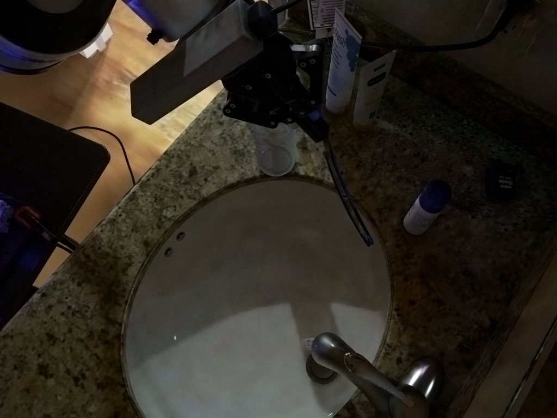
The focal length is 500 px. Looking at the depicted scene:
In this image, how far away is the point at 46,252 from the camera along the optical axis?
855 mm

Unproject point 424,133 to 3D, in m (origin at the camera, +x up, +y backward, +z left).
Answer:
(0.120, -0.794, -0.232)

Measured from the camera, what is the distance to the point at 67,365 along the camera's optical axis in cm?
67.6

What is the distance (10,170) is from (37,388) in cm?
43.2

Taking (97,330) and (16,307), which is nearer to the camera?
(97,330)

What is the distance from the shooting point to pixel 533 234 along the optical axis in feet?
2.395

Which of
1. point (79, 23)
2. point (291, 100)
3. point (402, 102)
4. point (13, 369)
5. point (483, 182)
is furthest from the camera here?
point (402, 102)

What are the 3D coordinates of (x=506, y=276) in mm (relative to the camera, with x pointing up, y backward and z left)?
(-96, -709, -324)

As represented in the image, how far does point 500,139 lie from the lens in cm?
78.8

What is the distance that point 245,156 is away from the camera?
0.785 meters

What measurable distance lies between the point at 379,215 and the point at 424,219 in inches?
3.35

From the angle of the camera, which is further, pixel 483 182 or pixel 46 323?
pixel 483 182

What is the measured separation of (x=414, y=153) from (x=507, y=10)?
25.2 centimetres

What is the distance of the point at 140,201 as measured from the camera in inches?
29.96

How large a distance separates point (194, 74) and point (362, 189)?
0.440m

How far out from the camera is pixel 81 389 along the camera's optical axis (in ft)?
2.180

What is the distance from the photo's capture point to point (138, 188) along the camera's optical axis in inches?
30.25
